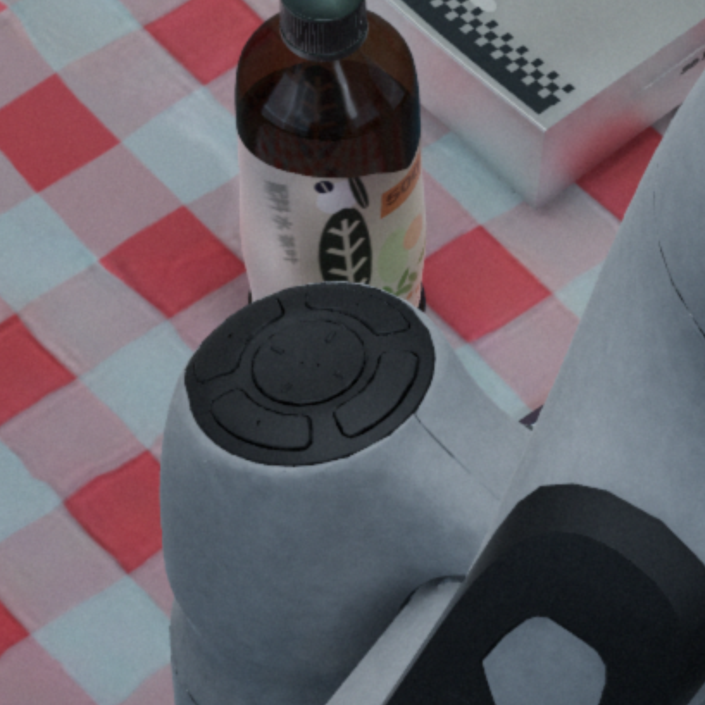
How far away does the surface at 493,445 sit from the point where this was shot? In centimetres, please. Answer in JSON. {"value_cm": 136}
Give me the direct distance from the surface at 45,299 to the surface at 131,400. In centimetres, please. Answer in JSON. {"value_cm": 6}
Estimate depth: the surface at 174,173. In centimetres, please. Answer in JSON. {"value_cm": 190}
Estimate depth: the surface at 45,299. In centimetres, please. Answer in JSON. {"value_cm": 186}
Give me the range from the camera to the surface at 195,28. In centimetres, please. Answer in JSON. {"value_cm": 194}
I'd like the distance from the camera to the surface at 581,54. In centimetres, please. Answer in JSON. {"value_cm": 187}
